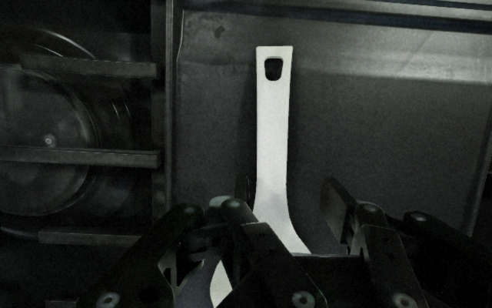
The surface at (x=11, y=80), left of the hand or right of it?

left

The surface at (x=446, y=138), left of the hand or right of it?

right

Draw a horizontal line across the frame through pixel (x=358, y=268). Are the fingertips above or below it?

above

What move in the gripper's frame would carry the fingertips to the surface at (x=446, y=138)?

right: 4.8 in / up: 0.8 in / forward: 1.3 in

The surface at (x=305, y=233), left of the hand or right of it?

right

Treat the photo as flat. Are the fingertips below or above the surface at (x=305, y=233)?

above

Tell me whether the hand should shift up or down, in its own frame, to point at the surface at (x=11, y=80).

up

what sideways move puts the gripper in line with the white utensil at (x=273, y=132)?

left: 0.2 in

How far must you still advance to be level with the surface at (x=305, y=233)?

1.0 in

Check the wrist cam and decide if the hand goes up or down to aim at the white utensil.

up

